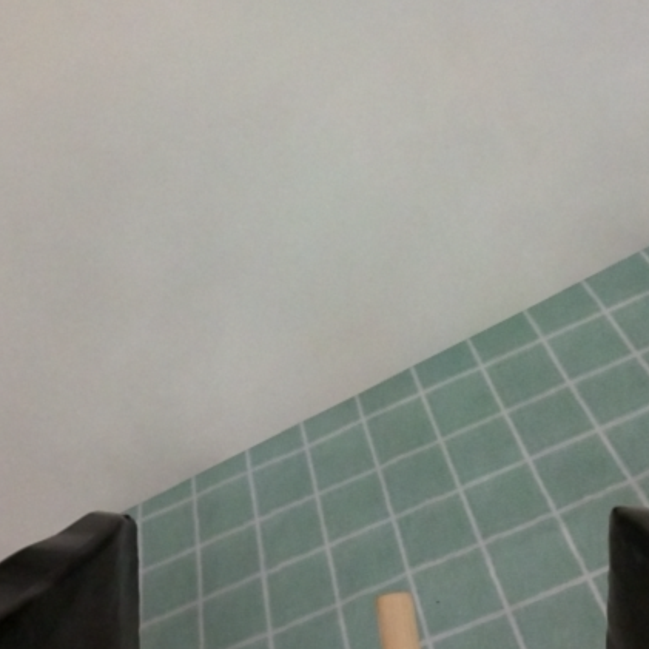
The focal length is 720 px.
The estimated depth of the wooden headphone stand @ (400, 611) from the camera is 0.214m.
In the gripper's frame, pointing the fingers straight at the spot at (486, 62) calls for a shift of 0.092m to the right and 0.126m up.
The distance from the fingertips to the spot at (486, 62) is 0.368m.
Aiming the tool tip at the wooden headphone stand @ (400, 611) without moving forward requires 0.018m to the right and 0.075m down.
